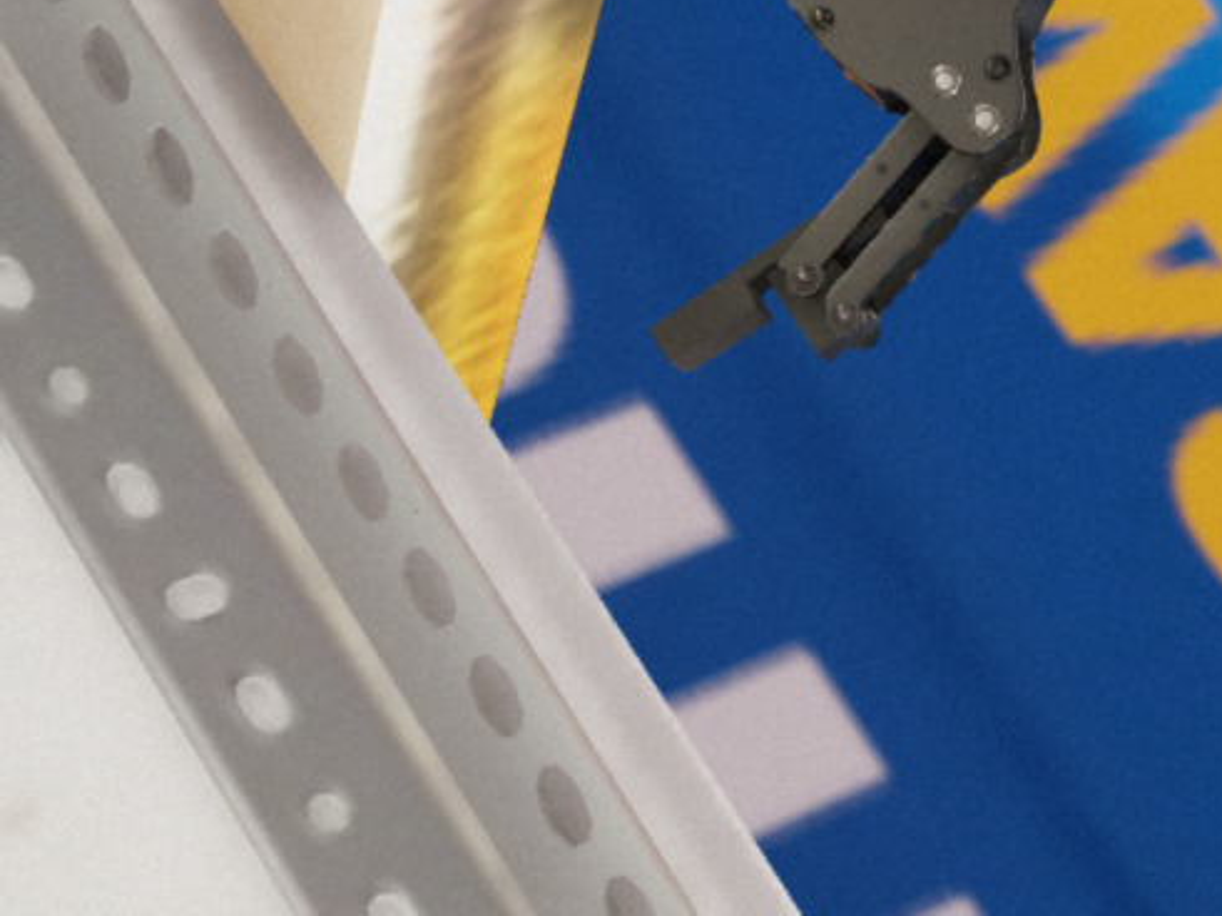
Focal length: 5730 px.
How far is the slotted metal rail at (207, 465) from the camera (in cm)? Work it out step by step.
Real size ~ 5.1 cm
Edge pixels: (75, 549), (360, 371)
Size in the image = sqrt((360 - 75)**2 + (549 - 371)**2) = 336 px
Distance = focal length * real size / size in the image = 5730 * 5.1 / 336 = 87.0 cm
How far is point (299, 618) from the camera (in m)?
0.859
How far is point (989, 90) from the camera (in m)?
1.025
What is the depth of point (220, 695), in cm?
84.6
